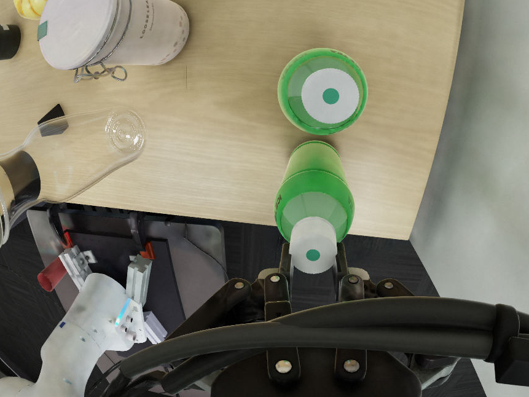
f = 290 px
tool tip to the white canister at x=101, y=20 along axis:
3 centimetres
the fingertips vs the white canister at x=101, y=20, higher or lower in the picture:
Lower
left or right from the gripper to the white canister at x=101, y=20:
Left
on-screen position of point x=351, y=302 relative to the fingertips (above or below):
Below
